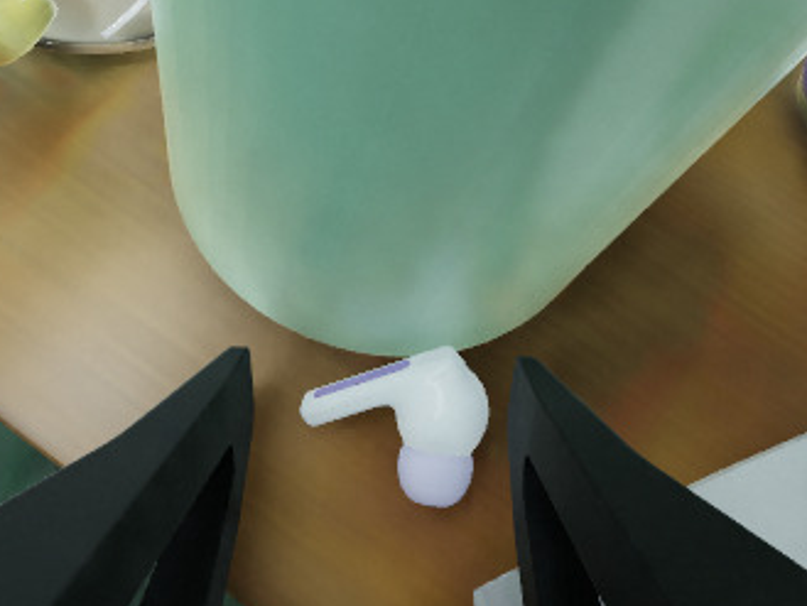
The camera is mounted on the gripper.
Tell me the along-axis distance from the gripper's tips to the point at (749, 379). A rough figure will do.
about 2 cm
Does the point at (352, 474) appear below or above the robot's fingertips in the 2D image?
below
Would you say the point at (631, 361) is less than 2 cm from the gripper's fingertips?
no
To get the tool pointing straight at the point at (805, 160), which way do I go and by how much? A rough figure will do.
right 9 cm / up 1 cm
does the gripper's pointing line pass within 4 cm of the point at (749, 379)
no
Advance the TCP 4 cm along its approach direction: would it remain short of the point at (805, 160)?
yes
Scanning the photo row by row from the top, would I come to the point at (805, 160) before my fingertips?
yes
